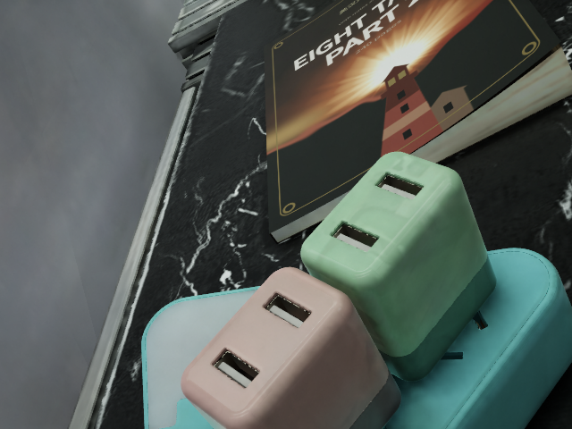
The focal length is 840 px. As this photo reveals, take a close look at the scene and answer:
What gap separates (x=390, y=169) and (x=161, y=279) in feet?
0.708

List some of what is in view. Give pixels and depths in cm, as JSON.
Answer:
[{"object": "green plug", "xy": [410, 287], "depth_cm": 20.4}]

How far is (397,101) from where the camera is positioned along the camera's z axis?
15.25 inches

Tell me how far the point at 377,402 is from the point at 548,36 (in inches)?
7.42

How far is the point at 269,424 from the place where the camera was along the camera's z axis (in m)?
0.184

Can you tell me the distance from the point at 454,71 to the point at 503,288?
162mm

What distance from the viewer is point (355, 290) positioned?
19.7 cm

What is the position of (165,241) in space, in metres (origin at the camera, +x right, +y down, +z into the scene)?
(-0.062, 0.014, 0.434)

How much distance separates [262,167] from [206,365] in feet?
0.821

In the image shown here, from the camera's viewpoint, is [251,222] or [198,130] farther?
[198,130]

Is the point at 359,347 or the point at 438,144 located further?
the point at 438,144

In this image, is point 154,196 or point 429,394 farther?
point 154,196

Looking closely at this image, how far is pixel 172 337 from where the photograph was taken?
273mm

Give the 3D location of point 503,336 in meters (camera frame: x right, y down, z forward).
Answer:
(0.058, 0.032, 0.221)

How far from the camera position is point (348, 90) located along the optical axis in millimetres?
428

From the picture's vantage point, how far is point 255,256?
1.240 feet

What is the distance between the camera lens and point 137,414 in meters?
0.338

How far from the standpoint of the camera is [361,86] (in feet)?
1.384
